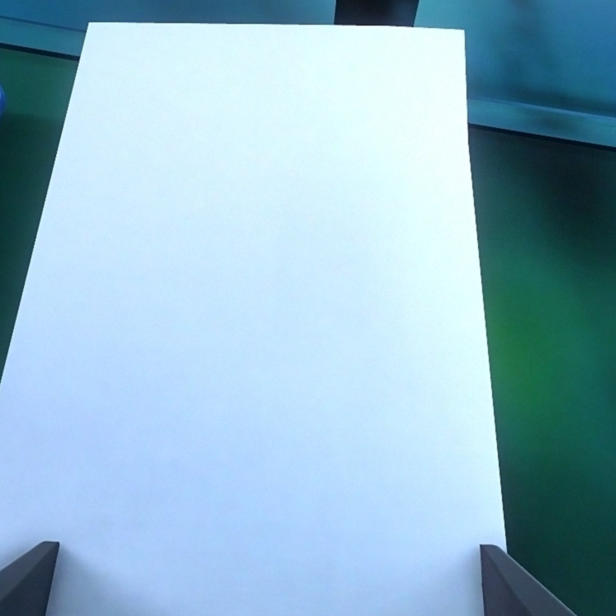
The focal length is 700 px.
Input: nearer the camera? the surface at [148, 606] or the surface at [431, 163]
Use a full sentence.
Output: In this photo, of the surface at [148, 606] and the surface at [431, 163], the one closer to the camera is the surface at [148, 606].
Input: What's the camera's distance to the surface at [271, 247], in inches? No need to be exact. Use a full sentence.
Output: The estimated depth of the surface at [271, 247] from the camera is 5 in.
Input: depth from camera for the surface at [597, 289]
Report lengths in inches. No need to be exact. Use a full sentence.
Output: The distance between the lens and the surface at [597, 289] is 21 in.
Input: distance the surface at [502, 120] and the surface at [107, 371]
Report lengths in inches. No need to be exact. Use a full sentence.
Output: The vector from the surface at [502, 120] to the surface at [107, 371] has a length of 22 in.
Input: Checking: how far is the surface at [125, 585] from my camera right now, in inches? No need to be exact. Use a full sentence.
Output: The depth of the surface at [125, 585] is 4 in.
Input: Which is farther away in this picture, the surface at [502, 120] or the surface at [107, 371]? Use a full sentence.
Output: Looking at the surface at [502, 120] and the surface at [107, 371], the one further back is the surface at [502, 120].
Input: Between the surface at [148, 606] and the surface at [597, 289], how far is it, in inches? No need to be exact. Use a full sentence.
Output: The straight-line distance between the surface at [597, 289] and the surface at [148, 606] is 20 in.
